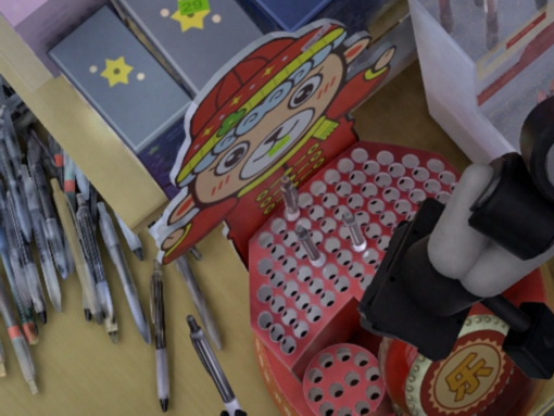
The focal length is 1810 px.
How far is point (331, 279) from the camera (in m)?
1.50
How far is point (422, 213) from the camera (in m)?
1.28
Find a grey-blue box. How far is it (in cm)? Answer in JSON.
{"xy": [136, 112], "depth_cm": 132.7}
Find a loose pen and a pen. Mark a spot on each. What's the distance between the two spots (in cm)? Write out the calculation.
Loose pen: pixel (160, 335), depth ~ 166.1 cm
Pen: pixel (89, 286), depth ~ 166.5 cm
Offset in the image plane ~ 7.9 cm
Depth offset = 166.5 - 166.1 = 0.4 cm
Straight-line distance = sqrt(offset in the image plane**2 + depth offset**2) = sqrt(7.9**2 + 0.4**2) = 7.9 cm
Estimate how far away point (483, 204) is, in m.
1.18
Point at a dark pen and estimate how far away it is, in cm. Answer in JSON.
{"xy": [203, 348], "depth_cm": 138.9}
